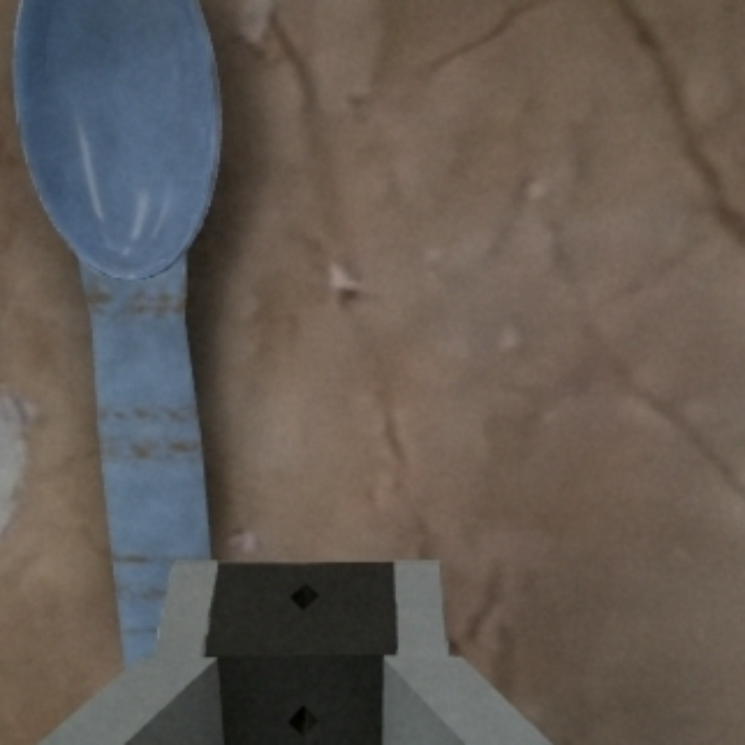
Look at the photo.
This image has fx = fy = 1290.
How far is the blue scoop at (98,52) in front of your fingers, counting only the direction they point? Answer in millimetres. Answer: About 105 mm along the axis.
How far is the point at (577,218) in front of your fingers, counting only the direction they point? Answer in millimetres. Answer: About 99 mm along the axis.
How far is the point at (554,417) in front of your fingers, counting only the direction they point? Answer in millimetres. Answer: About 90 mm along the axis.
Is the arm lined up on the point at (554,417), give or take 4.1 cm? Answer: No.
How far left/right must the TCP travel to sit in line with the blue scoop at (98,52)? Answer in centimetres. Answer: From here, 3.9 cm to the left.
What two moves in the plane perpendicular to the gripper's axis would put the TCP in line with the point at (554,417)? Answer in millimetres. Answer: Move the gripper 41 mm to the right and 32 mm down.
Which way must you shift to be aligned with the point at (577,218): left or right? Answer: Hmm, right.
